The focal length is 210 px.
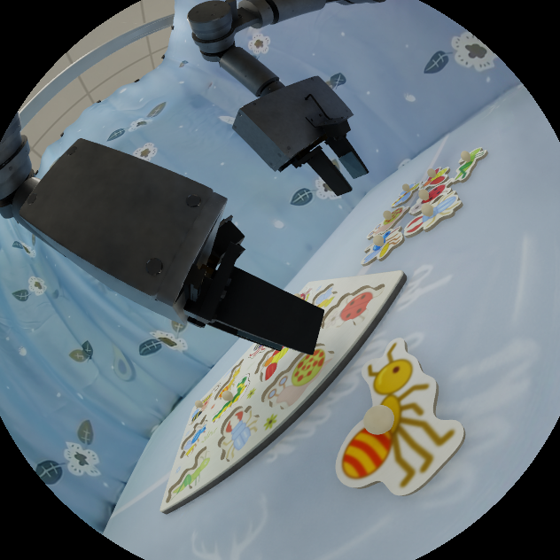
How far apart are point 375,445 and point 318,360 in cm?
9.0

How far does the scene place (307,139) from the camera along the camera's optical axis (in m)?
0.212

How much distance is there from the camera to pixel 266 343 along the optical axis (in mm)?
162

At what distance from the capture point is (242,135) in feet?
0.716

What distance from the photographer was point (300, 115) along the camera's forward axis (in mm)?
205

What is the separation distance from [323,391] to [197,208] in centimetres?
12.1

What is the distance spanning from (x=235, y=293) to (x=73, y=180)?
0.095 meters

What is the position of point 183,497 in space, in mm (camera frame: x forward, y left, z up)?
(96, 77, -175)

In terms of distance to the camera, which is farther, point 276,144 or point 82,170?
point 276,144

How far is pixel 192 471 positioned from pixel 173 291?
0.197 metres

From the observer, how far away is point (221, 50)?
0.158 meters

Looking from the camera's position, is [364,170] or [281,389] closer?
[281,389]

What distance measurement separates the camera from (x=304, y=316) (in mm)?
128

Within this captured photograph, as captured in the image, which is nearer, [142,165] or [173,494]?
[142,165]

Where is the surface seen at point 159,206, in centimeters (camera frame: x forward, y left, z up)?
(6.1, 4.1, 2.5)

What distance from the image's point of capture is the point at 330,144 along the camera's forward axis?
10.24 inches

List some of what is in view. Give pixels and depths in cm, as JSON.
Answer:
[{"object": "white puzzle board", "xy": [276, 377], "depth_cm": 17.5}]

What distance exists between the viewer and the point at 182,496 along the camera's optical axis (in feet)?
0.320
